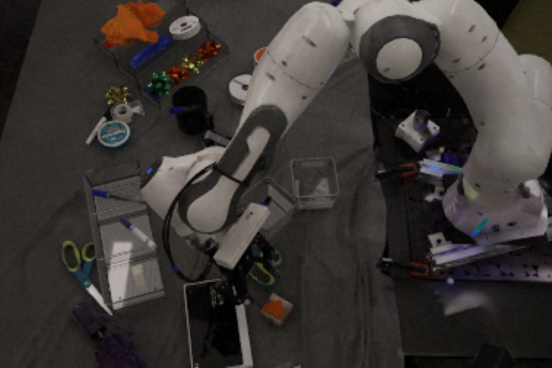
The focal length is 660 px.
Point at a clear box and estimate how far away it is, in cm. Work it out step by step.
Pixel: (308, 168)
Endpoints: (313, 158), (316, 208)
Span in the image = √((316 − 313)² + (208 − 158)²) = 50 px
Physical span ≈ 11.6 cm
Depth = focal length × physical span ÷ span in the image = 660 × 11.6 ÷ 50 = 153.1 cm
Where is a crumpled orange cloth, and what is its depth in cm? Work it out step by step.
Pixel: (129, 22)
Endpoints: (102, 27), (160, 18)
Span in the image = √((160 − 102)² + (27 − 18)²) = 59 px
Physical span ≈ 14.8 cm
Depth = focal length × physical span ÷ span in the image = 660 × 14.8 ÷ 59 = 165.6 cm
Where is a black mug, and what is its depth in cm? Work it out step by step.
Pixel: (193, 95)
Endpoints: (184, 86), (199, 134)
Span in the image = √((199 − 184)² + (134 − 86)²) = 50 px
Physical span ≈ 12.2 cm
Depth = focal length × physical span ÷ span in the image = 660 × 12.2 ÷ 50 = 161.0 cm
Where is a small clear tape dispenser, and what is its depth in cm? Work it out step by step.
Pixel: (124, 107)
Endpoints: (110, 112), (142, 112)
Span in the image = 142 − 110 = 32 px
Physical span ≈ 7.9 cm
Depth = focal length × physical span ÷ span in the image = 660 × 7.9 ÷ 32 = 162.9 cm
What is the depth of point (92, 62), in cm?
177.2
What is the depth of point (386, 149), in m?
1.611
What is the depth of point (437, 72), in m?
2.684
